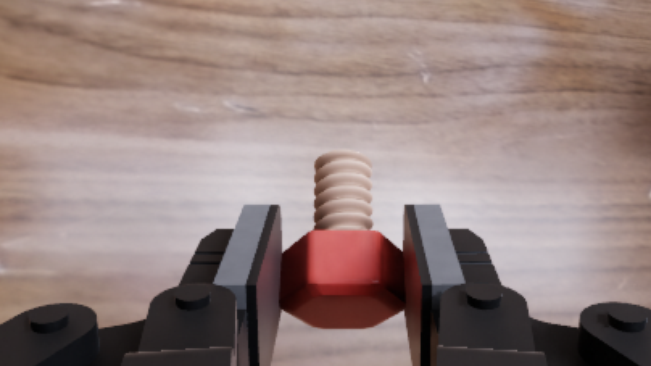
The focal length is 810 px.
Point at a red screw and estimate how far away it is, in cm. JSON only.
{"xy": [342, 284], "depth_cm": 14.4}
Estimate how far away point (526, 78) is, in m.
0.292
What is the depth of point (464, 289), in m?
0.116
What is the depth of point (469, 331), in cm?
10.5
